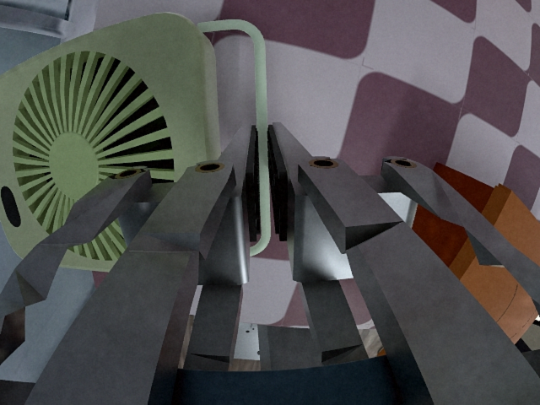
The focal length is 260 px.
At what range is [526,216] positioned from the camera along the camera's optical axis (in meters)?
0.104

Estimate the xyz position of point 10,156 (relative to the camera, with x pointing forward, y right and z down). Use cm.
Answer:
(10.1, -15.8, -2.8)

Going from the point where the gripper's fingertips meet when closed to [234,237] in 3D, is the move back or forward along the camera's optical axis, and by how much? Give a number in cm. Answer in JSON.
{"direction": "back", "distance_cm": 7.8}

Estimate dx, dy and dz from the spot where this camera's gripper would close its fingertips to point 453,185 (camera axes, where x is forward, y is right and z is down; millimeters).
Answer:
(12, 124, 18)

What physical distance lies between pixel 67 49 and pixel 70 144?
4.9cm

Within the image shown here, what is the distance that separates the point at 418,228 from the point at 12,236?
0.963 ft

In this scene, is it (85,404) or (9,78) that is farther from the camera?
(9,78)

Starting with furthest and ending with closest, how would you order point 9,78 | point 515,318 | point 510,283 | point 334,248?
point 515,318 → point 510,283 → point 9,78 → point 334,248

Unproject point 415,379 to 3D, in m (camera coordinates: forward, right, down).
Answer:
(0.013, 0.010, 0.012)

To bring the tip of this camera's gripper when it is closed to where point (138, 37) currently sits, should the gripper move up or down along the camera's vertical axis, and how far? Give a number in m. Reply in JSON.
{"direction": "up", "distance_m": 0.041}

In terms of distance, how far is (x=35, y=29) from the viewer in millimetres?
249

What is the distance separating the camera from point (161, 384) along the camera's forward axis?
14 millimetres

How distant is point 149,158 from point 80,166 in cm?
4.0

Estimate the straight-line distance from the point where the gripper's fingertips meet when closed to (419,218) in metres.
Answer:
0.122

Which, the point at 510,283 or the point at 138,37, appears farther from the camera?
the point at 510,283

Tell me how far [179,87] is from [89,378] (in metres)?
0.106

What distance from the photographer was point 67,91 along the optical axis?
0.300ft

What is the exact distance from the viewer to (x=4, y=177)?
0.105 m

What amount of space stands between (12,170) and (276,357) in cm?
59.7

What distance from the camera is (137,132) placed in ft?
0.383

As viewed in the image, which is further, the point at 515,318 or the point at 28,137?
the point at 515,318

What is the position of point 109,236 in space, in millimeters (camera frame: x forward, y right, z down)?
(124, -89, 19)

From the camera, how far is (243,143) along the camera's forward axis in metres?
0.087

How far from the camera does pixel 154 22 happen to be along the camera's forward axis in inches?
3.31

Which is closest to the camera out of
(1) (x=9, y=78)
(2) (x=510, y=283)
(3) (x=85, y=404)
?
(3) (x=85, y=404)

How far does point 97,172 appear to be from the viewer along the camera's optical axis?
0.105 metres

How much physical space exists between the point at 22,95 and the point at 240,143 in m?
0.133
